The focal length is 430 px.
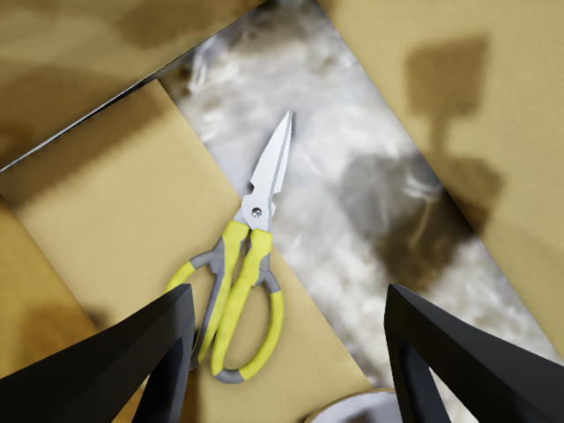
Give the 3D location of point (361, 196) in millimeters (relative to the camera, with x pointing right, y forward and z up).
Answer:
(65, 348, 13)

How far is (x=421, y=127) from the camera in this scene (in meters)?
0.332

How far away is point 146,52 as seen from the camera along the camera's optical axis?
29.0 cm

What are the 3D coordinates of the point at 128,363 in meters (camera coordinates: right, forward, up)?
(-0.026, 0.072, -0.026)

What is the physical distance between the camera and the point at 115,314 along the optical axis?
310mm

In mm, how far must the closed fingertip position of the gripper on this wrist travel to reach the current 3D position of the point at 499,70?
193

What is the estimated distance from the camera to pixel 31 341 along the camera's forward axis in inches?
8.59

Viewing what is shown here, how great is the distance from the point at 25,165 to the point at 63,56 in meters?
0.110

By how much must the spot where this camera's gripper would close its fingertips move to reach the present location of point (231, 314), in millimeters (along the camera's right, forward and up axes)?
(-39, 192, -49)

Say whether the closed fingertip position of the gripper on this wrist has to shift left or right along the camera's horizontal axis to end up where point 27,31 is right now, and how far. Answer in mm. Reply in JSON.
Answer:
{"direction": "left", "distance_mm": 121}

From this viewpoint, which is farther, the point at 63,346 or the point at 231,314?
the point at 231,314

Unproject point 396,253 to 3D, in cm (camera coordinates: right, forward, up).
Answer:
(9.3, 34.9, -3.4)

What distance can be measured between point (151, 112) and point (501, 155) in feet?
0.812

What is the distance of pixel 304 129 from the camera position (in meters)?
0.345

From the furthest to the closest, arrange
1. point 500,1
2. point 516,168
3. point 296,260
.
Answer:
point 296,260 → point 516,168 → point 500,1

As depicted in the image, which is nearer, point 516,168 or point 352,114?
point 516,168

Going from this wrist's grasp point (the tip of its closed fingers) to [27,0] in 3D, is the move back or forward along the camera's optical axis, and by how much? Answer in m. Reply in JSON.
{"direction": "forward", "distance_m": 0.066}

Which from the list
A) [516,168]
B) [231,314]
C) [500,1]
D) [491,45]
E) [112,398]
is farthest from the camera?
[231,314]

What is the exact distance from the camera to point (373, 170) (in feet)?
1.151

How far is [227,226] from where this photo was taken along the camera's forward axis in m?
0.317

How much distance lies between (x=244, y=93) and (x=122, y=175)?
113 millimetres

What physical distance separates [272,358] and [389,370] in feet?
0.312

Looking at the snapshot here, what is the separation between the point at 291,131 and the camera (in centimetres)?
34.3

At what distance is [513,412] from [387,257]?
0.295 meters

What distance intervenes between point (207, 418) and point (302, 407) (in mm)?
71

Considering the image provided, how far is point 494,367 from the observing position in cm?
6.4

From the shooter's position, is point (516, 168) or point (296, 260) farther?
point (296, 260)
